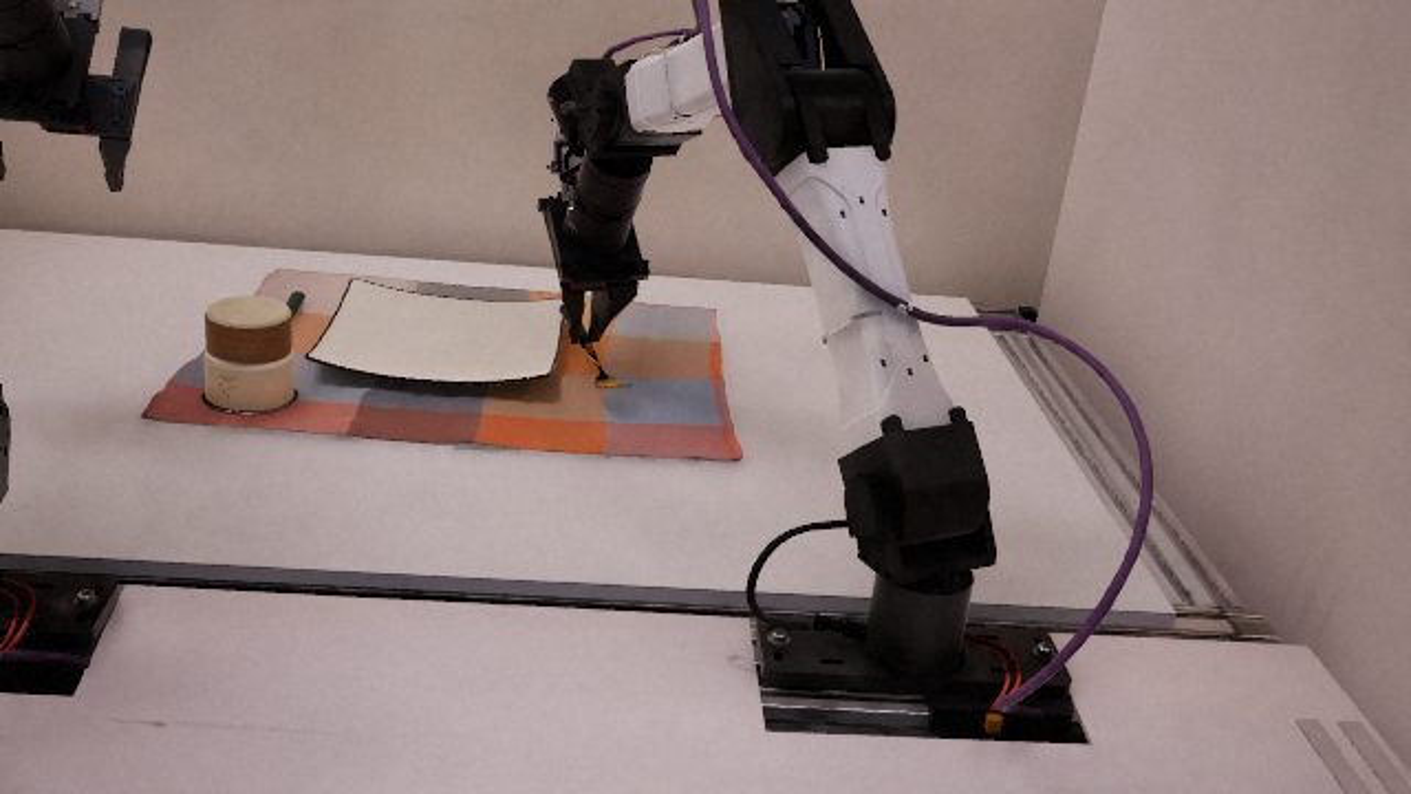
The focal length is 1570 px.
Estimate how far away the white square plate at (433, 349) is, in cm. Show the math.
Physical size ≈ 21.8 cm
Opposite edges: (328, 324), (559, 347)
Size in the image = √((559 − 328)² + (347 − 324)²) = 232 px
Depth = focal length × physical size ÷ size in the image = 1570 × 21.8 ÷ 232 = 147.5 cm
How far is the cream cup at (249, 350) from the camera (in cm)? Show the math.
Physical size ≈ 10.2 cm
Opposite edges: (249, 295), (249, 414)
Size in the image = 414 − 295 = 119 px
Depth = focal length × physical size ÷ size in the image = 1570 × 10.2 ÷ 119 = 134.6 cm
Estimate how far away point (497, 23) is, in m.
1.640
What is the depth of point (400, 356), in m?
1.433
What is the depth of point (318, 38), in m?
1.634
